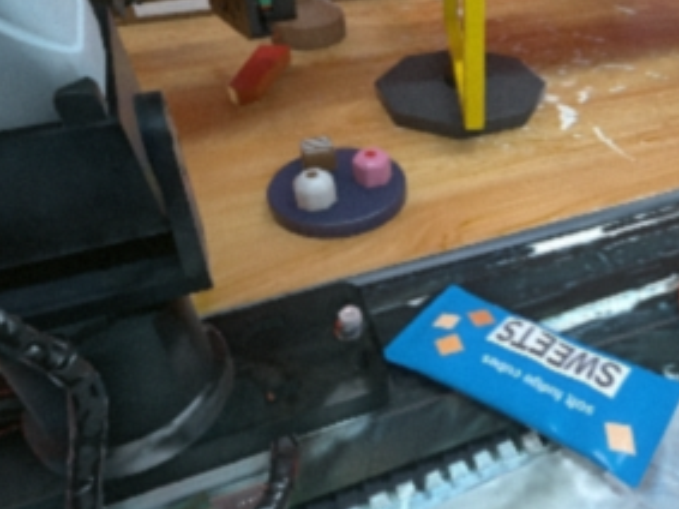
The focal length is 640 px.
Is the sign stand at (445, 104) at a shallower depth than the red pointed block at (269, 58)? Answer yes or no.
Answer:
Yes.
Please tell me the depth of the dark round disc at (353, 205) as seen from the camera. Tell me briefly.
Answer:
Looking through the camera, the dark round disc at (353, 205) is about 38.3cm away.
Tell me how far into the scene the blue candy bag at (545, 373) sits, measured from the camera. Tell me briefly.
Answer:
The range from the camera to the blue candy bag at (545, 373) is 26.5cm.
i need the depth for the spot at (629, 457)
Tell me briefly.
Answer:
The z-distance from the camera to the spot at (629, 457) is 23.2cm.
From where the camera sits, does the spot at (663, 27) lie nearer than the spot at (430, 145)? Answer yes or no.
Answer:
No.
